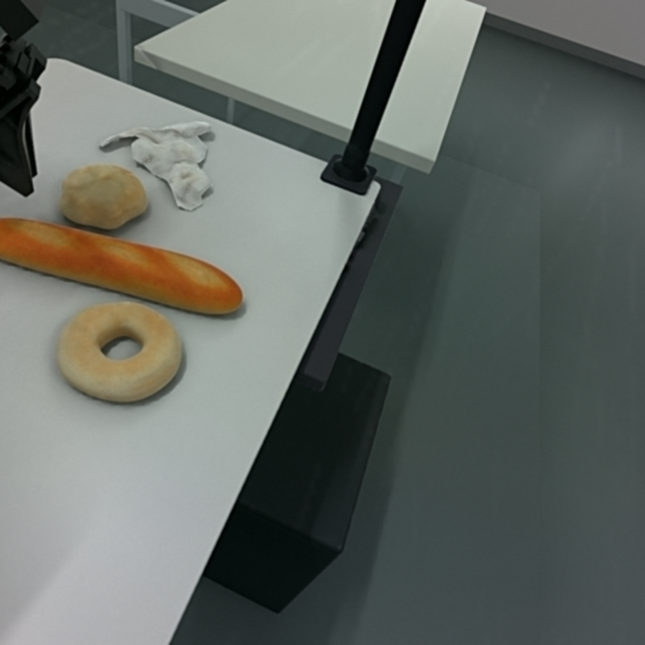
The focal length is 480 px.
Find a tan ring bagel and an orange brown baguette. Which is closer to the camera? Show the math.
Tan ring bagel: pixel (74, 352), depth: about 42.1 cm
Orange brown baguette: pixel (193, 277), depth: about 49.5 cm
Comparison: 42.1 < 49.5
Closer to the camera: tan ring bagel
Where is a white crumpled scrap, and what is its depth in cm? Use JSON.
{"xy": [168, 146], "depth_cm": 67.7}
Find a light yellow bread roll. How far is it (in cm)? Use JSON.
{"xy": [110, 197], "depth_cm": 55.2}
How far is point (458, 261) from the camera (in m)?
1.941
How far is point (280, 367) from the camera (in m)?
0.488
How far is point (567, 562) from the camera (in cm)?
120.9
